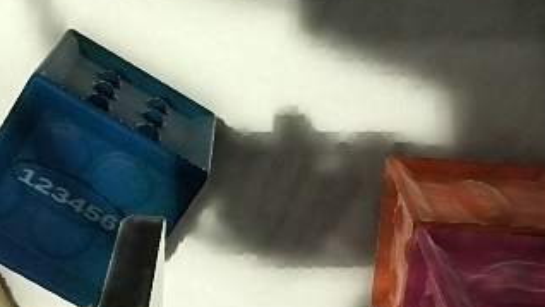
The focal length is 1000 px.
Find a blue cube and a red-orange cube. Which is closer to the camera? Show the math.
Blue cube: at (76, 165), depth ≈ 26.8 cm
Red-orange cube: at (489, 184), depth ≈ 30.7 cm
Depths: 26.8 < 30.7
Closer to the camera: blue cube
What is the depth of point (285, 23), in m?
0.305
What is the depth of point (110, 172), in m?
0.268
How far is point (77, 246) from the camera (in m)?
0.275
